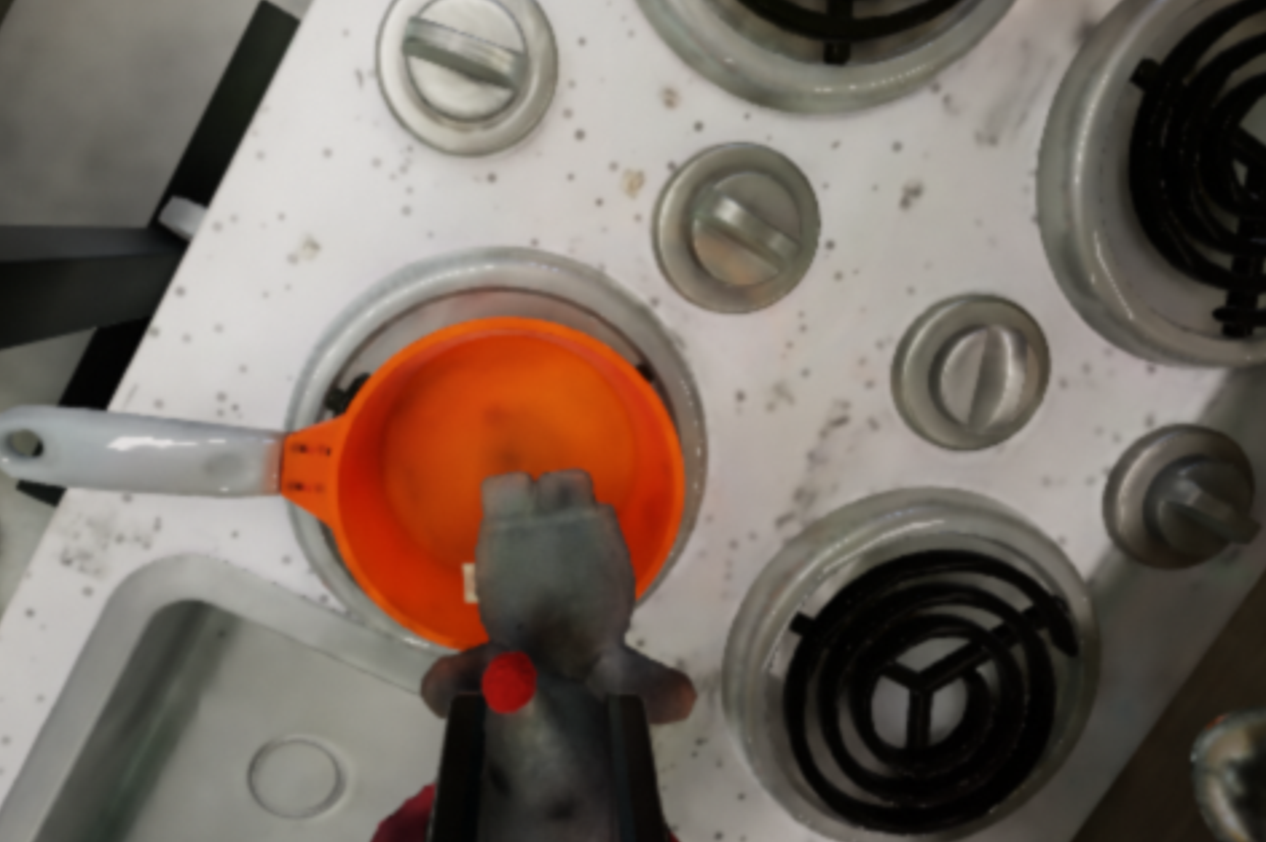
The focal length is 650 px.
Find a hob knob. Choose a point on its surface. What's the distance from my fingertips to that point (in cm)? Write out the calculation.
Where the fingertips would meet: pixel (548, 728), depth ≈ 11.5 cm
Hob knob: pixel (999, 392), depth ≈ 19.9 cm
Forward = object depth - fingertip depth = 19.9 - 11.5 = 8.4 cm
Right of the fingertips ≈ 13.8 cm
Down from the fingertips ≈ -5.1 cm
Distance = √(forward² + right² + down²) = √(8.4² + 13.8² + (-5.1)²) = 16.9 cm
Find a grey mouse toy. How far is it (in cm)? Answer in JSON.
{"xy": [535, 551], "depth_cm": 12.7}
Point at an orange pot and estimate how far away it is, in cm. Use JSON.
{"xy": [363, 459], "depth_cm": 17.2}
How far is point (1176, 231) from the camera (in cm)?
19.7
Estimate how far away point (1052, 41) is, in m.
0.203
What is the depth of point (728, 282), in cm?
19.5
